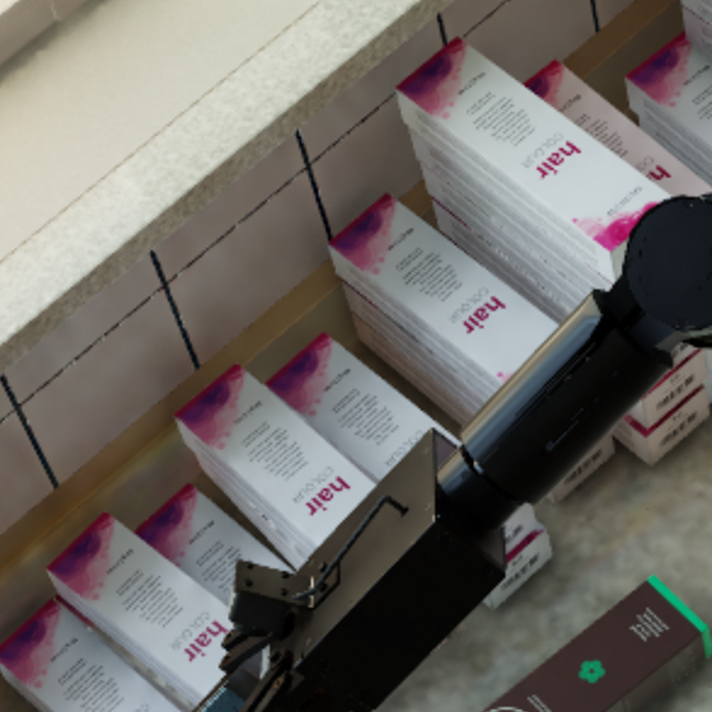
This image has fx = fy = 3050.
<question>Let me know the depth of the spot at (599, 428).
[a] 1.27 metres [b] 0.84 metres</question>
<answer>a</answer>
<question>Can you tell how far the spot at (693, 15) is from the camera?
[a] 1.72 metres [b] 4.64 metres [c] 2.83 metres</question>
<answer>a</answer>
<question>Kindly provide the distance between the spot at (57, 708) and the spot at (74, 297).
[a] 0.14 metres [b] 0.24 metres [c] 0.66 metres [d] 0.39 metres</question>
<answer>b</answer>
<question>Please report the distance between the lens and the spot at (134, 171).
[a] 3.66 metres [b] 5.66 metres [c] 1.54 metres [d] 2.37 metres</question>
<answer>c</answer>
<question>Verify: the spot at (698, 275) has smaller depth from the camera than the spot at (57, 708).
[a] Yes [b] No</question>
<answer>a</answer>
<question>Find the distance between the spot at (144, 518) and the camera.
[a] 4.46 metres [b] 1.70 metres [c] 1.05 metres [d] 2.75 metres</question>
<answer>b</answer>
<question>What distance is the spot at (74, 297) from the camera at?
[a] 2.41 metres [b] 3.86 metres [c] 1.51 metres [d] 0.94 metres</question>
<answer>c</answer>
